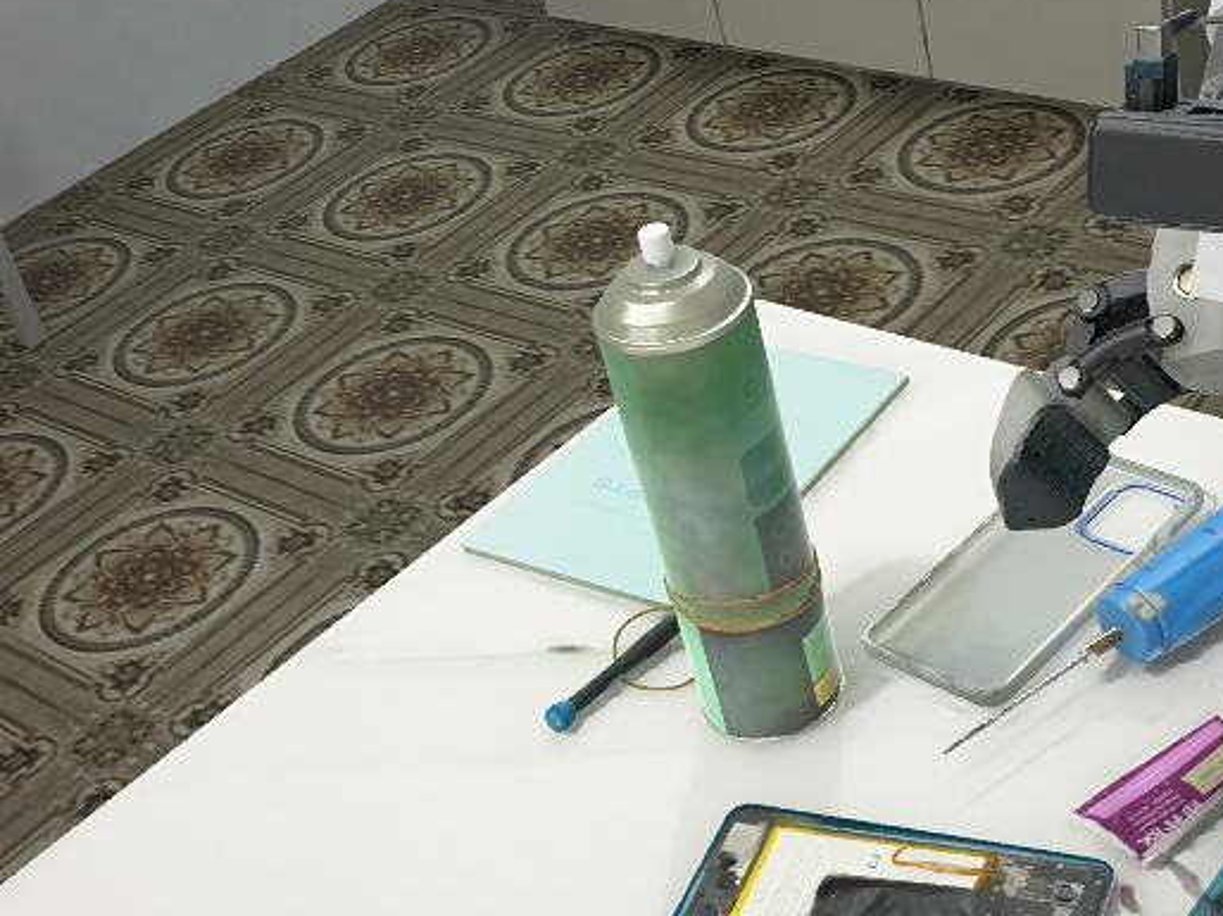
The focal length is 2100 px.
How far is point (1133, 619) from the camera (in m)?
0.881
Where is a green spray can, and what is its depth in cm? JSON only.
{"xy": [684, 408], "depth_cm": 81.2}
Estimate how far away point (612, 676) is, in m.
0.952
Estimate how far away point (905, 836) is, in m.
0.839
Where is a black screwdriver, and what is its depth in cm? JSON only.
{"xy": [626, 664], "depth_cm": 95.6}
